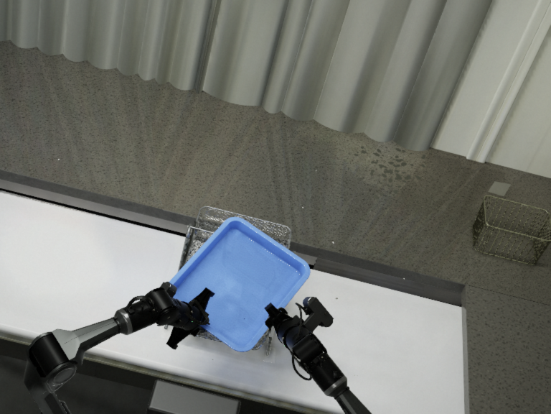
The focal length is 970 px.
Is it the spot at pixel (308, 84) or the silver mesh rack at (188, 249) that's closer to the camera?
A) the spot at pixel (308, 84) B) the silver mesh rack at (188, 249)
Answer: B) the silver mesh rack at (188, 249)
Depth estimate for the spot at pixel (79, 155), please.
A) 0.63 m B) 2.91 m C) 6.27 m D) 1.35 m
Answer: B) 2.91 m
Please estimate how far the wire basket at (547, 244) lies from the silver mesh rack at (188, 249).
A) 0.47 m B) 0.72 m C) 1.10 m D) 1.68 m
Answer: C) 1.10 m
